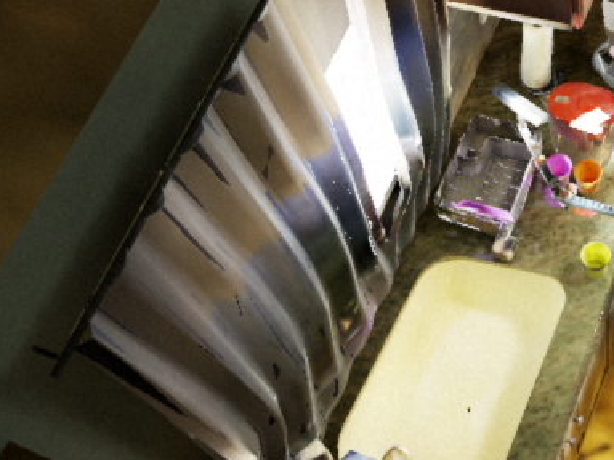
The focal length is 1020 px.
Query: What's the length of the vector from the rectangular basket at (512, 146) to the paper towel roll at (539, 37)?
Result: distance from the rectangular basket at (512, 146) to the paper towel roll at (539, 37) is roughly 32 centimeters
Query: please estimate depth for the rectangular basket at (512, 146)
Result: From the lens, the rectangular basket at (512, 146) is about 298 centimeters away.
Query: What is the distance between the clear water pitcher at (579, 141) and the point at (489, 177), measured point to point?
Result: Measured point to point, the clear water pitcher at (579, 141) and the point at (489, 177) are 29 centimeters apart.
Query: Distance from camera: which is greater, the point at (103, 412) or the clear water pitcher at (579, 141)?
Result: Looking at the point at (103, 412) and the clear water pitcher at (579, 141), the one further back is the clear water pitcher at (579, 141).
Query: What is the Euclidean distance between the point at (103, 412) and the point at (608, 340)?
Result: The straight-line distance between the point at (103, 412) and the point at (608, 340) is 195 centimeters.
